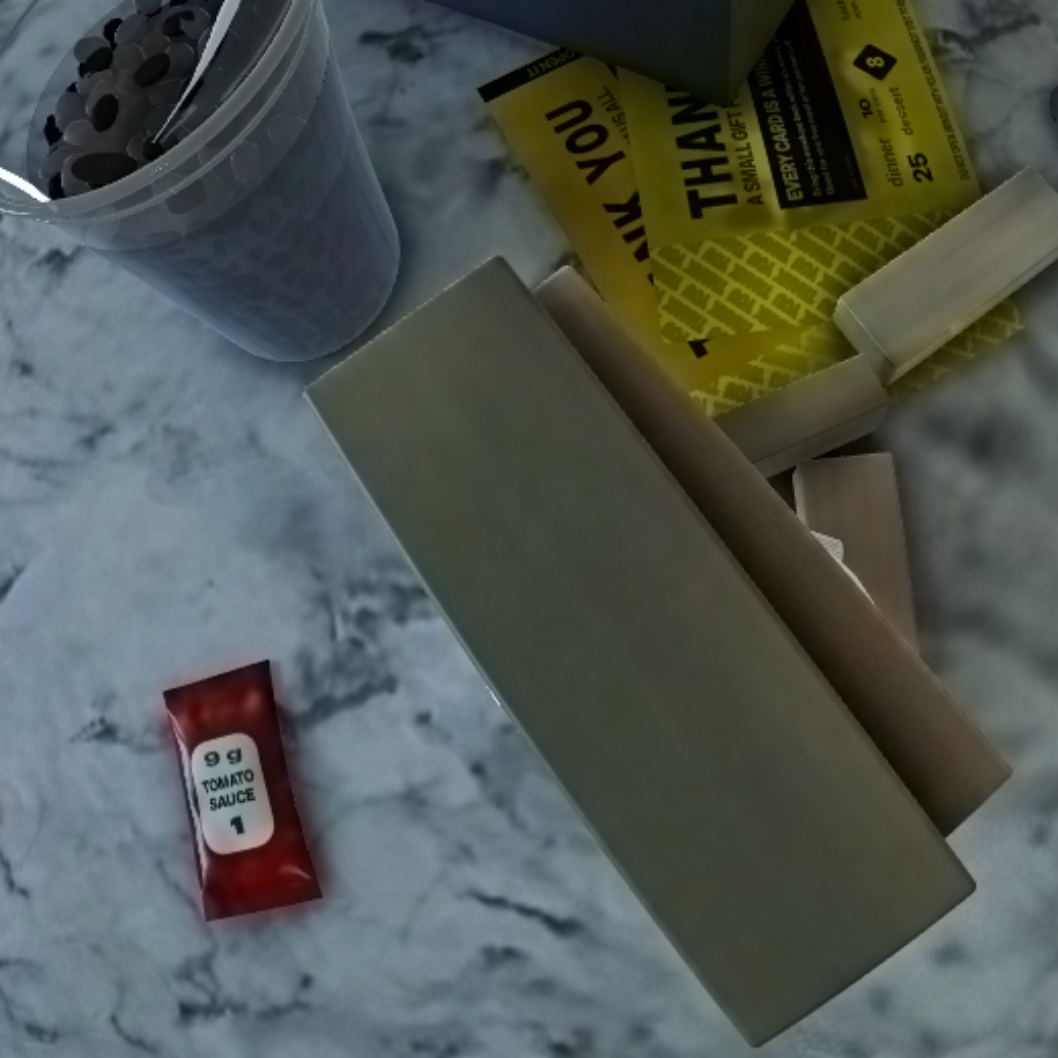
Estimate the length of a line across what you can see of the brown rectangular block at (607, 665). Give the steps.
Physical span ≈ 2.4 cm
Edge pixels: (518, 731), (741, 566)
Apparent span = √((741 − 518)² + (731 − 566)²) = 277 px
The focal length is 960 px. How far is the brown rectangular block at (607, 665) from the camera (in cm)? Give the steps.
Distance from the camera = focal length × physical span / apparent span = 960 × 2.4 / 277 = 8.3 cm
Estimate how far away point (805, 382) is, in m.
0.228
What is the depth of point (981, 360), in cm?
25.1
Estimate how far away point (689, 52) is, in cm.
26.5
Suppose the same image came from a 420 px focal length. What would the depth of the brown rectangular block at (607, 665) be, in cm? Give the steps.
Distance from the camera = focal length × physical span / apparent span = 420 × 2.4 / 277 = 3.6 cm
